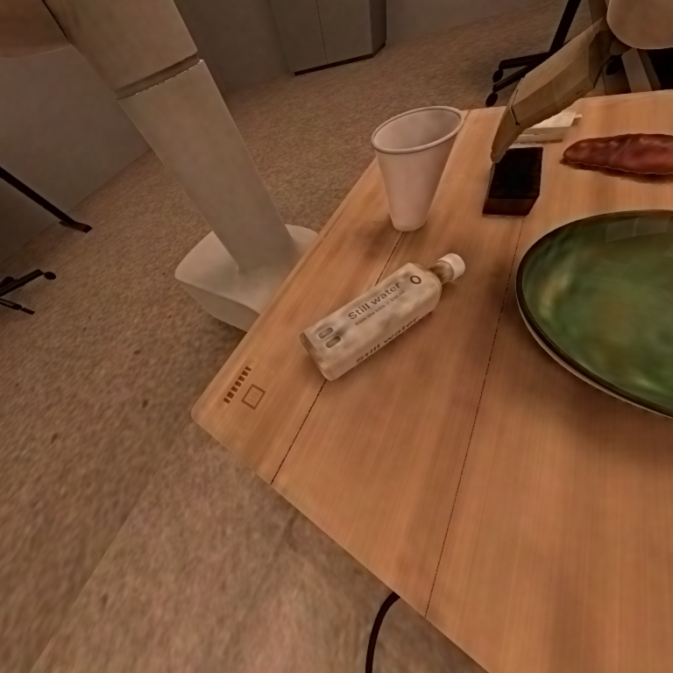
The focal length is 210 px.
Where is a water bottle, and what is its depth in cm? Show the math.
Position in the image: (349, 324)
Edges: (312, 359), (450, 265)
Size in the image = √((450 - 312)² + (359 - 265)²) = 167 px
Physical size ≈ 19.1 cm
Distance from the camera = focal length · physical size / size in the image = 210 · 19.1 / 167 = 24.0 cm
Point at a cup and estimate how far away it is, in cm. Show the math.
Position in the image: (407, 187)
Edges: (374, 148), (442, 175)
Size in the image = √((442 - 374)² + (175 - 148)²) = 73 px
Physical size ≈ 9.4 cm
Distance from the camera = focal length · physical size / size in the image = 210 · 9.4 / 73 = 27.0 cm
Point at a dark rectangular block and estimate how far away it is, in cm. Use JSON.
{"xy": [506, 187], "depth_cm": 30.1}
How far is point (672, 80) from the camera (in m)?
0.913
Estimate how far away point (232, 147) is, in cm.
40.6
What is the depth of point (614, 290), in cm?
21.9
